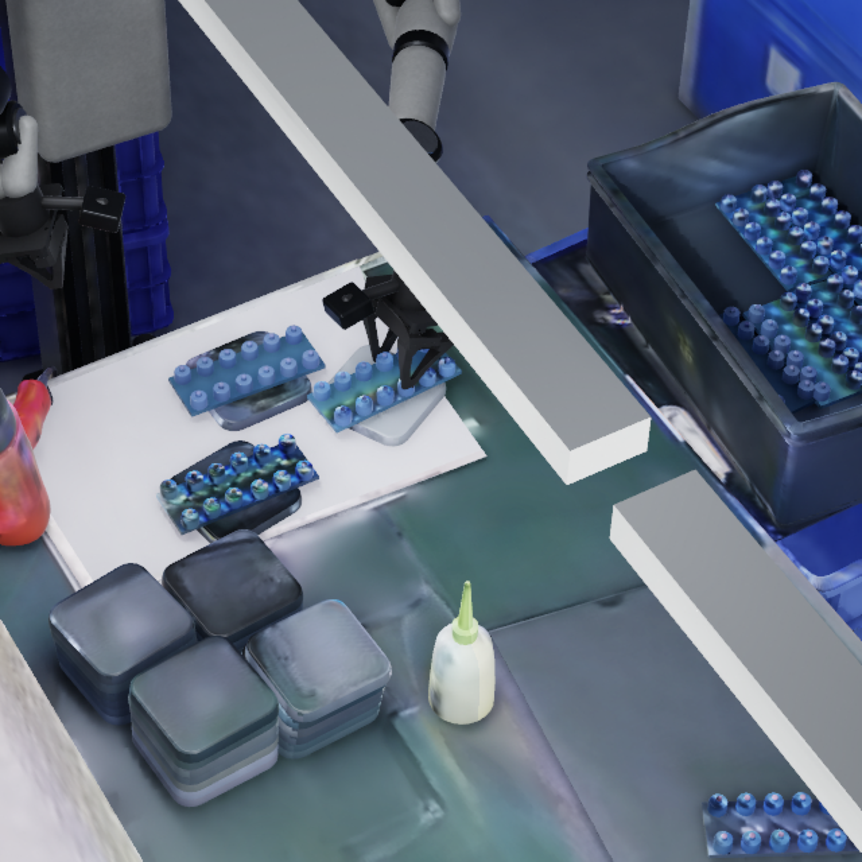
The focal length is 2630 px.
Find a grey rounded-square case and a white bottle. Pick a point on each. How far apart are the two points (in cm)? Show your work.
Grey rounded-square case: pixel (178, 706), depth ≈ 257.9 cm
White bottle: pixel (453, 699), depth ≈ 265.6 cm
Offset in the image plane ≈ 27.1 cm
Depth offset = 265.6 − 257.9 = 7.7 cm
Distance = √(offset in the image plane² + depth offset²) = √(27.1² + 7.7²) = 28.2 cm
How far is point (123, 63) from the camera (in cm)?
302.5
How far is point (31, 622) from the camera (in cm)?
276.2
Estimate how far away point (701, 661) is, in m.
2.742
